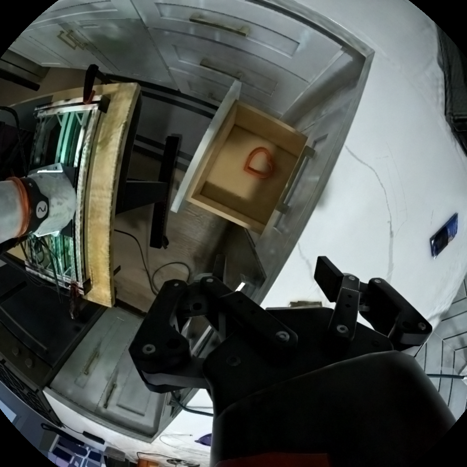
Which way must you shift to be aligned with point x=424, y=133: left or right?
right
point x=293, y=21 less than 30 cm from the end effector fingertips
no
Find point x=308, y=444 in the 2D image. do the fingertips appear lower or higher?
higher
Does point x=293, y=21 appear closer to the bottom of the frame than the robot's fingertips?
no
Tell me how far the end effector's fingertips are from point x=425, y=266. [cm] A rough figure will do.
roughly 39 cm
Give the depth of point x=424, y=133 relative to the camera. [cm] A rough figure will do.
roughly 22 cm
